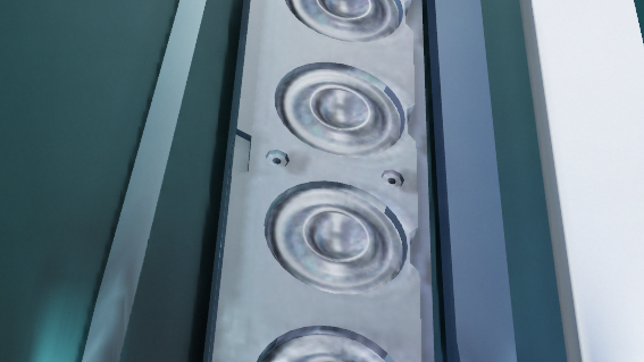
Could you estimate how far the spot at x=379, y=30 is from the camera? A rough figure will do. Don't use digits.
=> Forty centimetres
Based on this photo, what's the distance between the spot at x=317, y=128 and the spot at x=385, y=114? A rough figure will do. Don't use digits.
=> Two centimetres
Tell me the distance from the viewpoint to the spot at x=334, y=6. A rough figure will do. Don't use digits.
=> Forty centimetres
